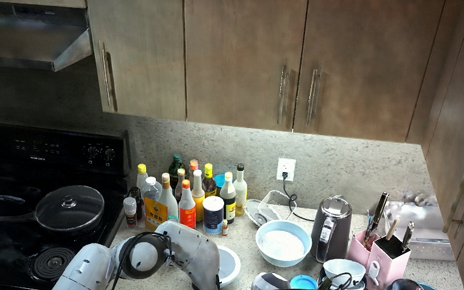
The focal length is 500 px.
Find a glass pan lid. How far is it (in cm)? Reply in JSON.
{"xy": [57, 208], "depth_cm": 196.9}
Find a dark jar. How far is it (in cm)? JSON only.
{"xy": [212, 212], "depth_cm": 201.3}
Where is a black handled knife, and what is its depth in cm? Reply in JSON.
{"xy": [379, 211], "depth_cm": 185.8}
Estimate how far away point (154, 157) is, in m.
2.187
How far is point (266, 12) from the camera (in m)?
1.453
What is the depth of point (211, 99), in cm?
164.7
